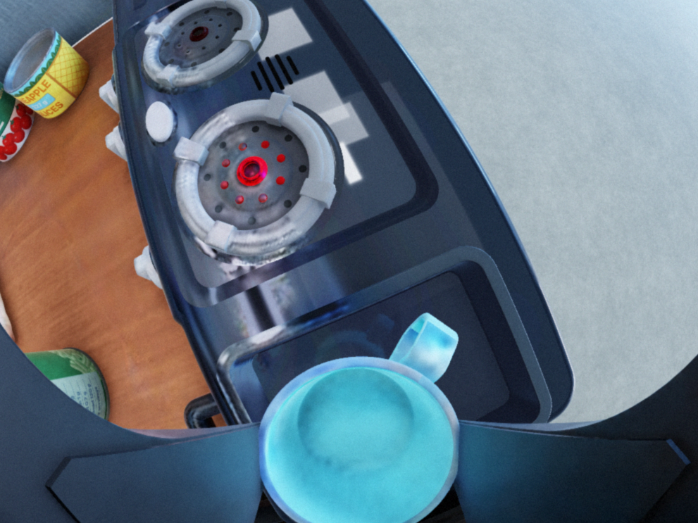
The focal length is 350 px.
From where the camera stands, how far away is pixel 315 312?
0.157m

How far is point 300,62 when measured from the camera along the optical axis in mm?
179

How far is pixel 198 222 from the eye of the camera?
158 mm

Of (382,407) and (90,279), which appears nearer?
(382,407)

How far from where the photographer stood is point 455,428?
0.093 meters

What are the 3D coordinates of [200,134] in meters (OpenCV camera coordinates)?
(-0.077, -0.067, 0.165)

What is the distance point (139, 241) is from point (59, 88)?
170mm

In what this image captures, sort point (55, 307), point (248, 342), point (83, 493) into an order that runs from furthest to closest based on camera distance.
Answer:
point (55, 307) → point (248, 342) → point (83, 493)

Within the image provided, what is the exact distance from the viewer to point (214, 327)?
0.158 meters

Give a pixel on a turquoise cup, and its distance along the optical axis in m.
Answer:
(374, 423), 0.129 m

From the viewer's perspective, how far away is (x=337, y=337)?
0.187 m

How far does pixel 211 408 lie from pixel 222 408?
12 millimetres

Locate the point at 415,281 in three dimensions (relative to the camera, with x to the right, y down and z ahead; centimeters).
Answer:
(3.0, 0.9, 15.8)

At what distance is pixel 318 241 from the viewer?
0.541ft

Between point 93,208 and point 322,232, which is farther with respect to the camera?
point 93,208

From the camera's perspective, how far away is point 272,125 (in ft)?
0.563

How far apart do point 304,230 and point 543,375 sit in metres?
0.138
